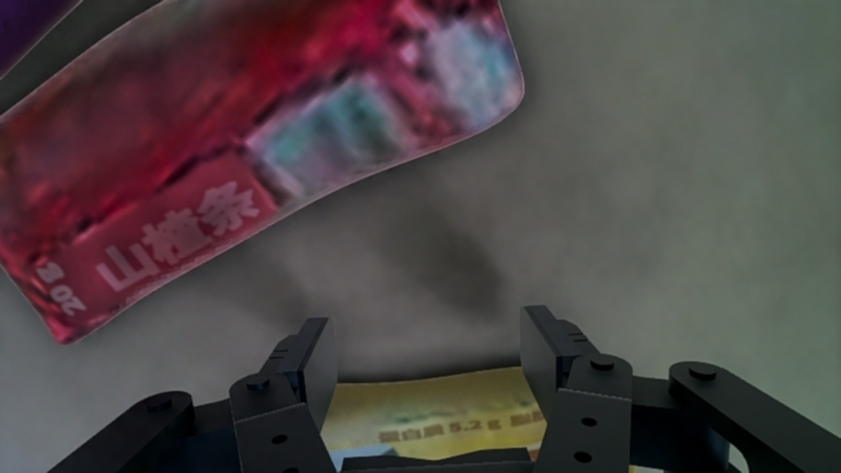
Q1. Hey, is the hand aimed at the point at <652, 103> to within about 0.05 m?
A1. no

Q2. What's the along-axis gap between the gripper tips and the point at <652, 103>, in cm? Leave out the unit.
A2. 0.7

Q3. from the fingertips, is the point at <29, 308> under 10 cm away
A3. no

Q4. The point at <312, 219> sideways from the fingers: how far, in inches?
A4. left by 1.4

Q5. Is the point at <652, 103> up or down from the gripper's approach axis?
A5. up

